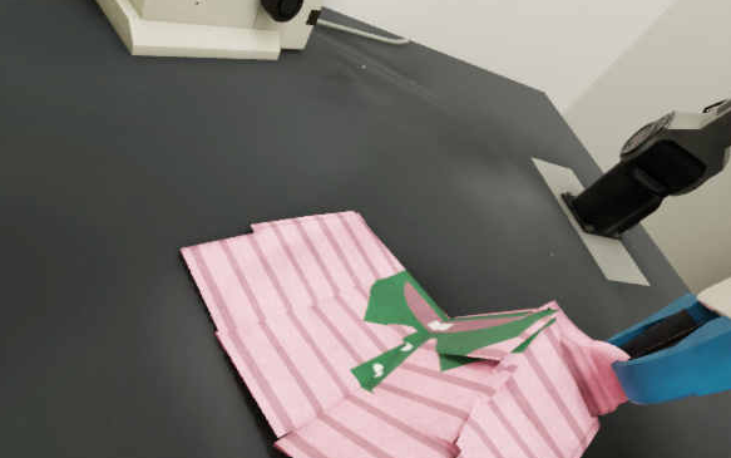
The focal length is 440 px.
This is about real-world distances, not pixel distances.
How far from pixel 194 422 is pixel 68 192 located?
208 millimetres

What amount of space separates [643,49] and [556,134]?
0.321m

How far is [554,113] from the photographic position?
106.1 centimetres

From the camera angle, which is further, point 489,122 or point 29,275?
point 489,122

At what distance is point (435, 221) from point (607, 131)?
0.927 meters

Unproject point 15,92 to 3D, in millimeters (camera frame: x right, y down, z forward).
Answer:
(-308, -118, 359)

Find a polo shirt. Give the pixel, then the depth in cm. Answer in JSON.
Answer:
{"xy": [487, 426], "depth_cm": 26.5}

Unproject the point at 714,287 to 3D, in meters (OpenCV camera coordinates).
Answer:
(0.222, 0.043, 0.331)

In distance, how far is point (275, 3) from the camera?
53.9 centimetres

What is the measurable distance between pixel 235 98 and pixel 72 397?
378 millimetres

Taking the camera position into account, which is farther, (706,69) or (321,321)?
(706,69)

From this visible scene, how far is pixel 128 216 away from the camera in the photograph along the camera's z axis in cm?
33.7

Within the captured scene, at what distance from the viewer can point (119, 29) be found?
0.479 m

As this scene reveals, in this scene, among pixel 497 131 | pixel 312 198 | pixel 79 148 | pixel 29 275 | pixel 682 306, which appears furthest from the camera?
pixel 497 131

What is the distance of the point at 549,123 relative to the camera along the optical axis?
3.288 feet

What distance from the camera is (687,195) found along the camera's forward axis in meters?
1.659

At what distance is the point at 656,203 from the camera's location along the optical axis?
74.5 cm

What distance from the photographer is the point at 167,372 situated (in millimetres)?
272
